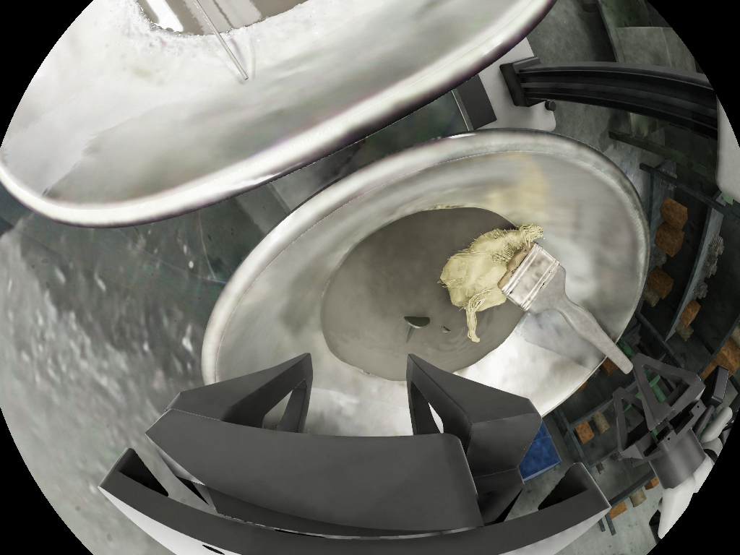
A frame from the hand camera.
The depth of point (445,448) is 4.3 cm.
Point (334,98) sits 6.9 cm from the camera.
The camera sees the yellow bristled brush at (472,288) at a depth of 19.1 cm.
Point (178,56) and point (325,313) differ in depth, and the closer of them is point (178,56).
